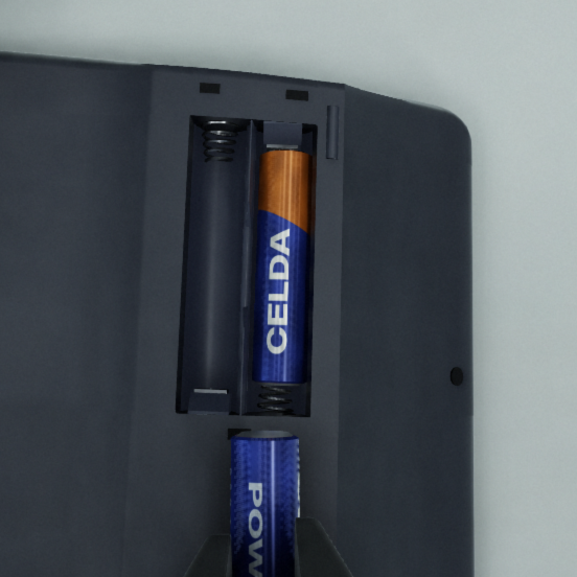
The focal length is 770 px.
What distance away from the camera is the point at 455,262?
16.4 centimetres

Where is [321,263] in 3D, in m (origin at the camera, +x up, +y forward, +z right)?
(0.004, 0.139, 0.006)

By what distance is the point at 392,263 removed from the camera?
0.152 meters

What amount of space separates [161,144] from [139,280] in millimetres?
26

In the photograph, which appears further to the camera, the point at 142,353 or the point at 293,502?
the point at 142,353

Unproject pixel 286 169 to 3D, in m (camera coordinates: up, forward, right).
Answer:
(0.022, 0.142, 0.000)

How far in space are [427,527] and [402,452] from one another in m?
0.016

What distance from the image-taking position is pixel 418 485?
0.503 feet

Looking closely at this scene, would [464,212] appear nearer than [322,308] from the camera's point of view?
No

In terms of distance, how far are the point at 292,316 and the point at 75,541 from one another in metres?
0.055

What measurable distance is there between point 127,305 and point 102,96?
0.040 meters

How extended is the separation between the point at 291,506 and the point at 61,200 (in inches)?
2.74

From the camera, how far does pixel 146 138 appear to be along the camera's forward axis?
0.141 m

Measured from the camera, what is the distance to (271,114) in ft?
0.466

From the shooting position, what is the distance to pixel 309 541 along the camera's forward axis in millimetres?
99

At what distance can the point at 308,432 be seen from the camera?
0.447 ft

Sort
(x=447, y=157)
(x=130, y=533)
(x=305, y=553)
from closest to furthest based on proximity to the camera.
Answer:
(x=305, y=553) < (x=130, y=533) < (x=447, y=157)

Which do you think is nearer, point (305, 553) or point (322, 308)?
point (305, 553)

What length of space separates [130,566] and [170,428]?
0.024 m

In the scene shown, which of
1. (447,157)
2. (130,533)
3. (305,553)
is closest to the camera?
(305,553)

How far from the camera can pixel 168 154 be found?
141mm

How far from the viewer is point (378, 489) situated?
0.476 feet

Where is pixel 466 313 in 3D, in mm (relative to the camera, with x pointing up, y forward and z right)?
(-5, 165, 38)
